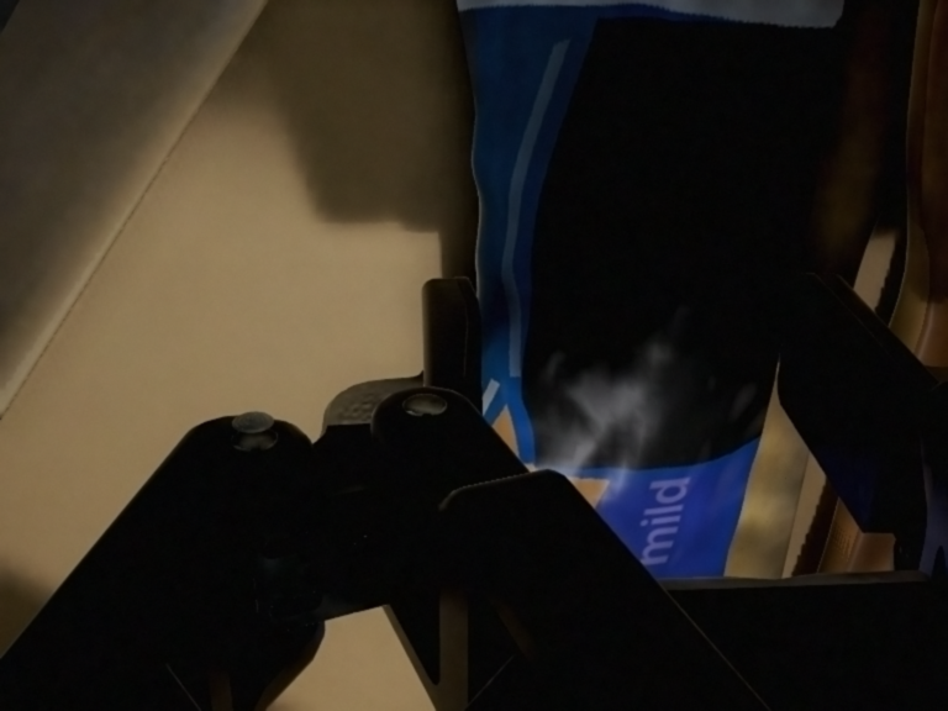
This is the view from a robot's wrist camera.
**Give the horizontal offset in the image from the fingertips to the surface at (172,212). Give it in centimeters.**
left: 7.0 centimetres

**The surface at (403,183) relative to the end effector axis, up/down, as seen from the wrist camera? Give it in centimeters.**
up: 1.8 centimetres

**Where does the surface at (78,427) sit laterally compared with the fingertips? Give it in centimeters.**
left: 9.1 centimetres

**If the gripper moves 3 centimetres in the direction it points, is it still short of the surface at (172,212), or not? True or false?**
false

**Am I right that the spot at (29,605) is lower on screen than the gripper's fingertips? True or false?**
true

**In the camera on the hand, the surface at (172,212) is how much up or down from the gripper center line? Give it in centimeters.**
up: 1.3 centimetres

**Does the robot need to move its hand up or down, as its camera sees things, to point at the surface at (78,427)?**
down

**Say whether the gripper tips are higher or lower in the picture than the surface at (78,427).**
higher

